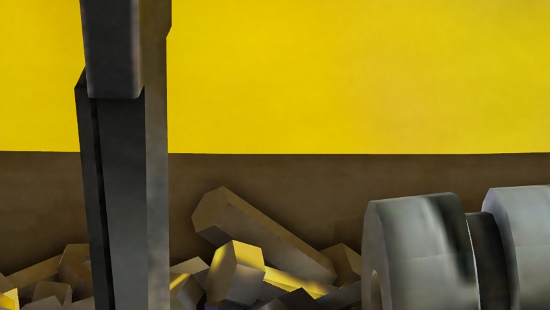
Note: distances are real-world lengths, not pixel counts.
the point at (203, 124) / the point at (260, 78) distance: 14 mm
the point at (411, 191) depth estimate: 551 mm
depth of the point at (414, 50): 485 mm
